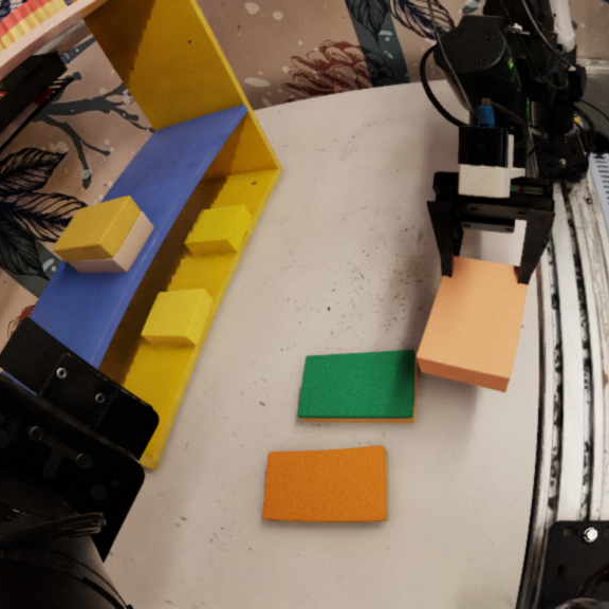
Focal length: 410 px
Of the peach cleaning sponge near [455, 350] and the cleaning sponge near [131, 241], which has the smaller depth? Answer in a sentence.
Out of the peach cleaning sponge near [455, 350] and the cleaning sponge near [131, 241], closest to the camera is the peach cleaning sponge.
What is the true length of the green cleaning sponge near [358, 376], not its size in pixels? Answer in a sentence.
The length of the green cleaning sponge near [358, 376] is about 11.5 cm.
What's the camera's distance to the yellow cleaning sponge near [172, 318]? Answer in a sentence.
Looking through the camera, the yellow cleaning sponge near [172, 318] is about 49.2 cm away.
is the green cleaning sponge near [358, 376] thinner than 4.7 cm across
no
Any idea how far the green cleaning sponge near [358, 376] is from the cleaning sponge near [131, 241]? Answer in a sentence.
The segment joining the green cleaning sponge near [358, 376] and the cleaning sponge near [131, 241] has a length of 28.2 cm.
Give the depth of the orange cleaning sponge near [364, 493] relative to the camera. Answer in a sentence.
By my estimate, the orange cleaning sponge near [364, 493] is 32.5 cm from the camera.
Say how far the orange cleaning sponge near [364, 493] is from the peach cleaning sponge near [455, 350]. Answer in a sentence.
The Euclidean distance from the orange cleaning sponge near [364, 493] to the peach cleaning sponge near [455, 350] measures 14.9 cm.
